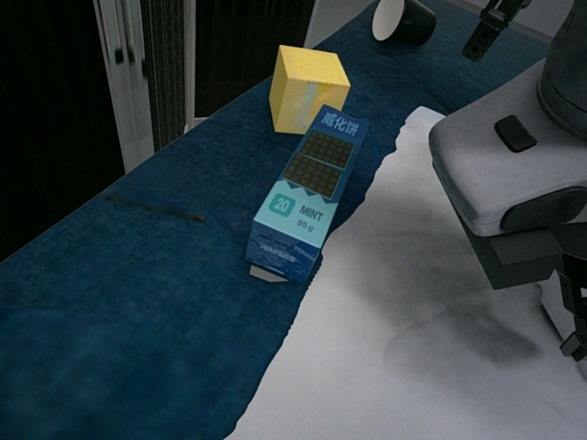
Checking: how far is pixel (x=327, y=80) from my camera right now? I'd say 383 mm.
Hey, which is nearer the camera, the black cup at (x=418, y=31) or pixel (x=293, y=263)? Going with pixel (x=293, y=263).
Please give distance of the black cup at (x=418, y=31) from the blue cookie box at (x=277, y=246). ~576 mm
